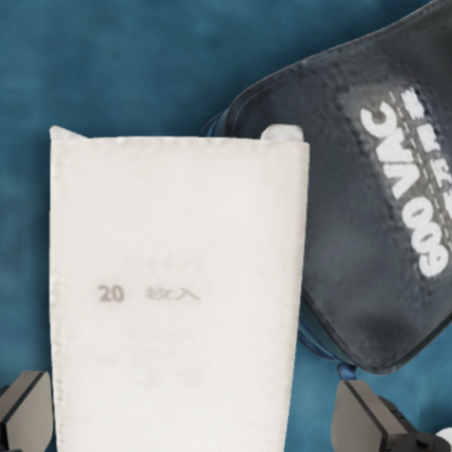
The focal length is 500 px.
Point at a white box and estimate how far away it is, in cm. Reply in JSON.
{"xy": [127, 284], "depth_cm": 14.6}
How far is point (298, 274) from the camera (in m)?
0.144
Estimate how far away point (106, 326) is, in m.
0.149
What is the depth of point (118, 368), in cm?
15.2
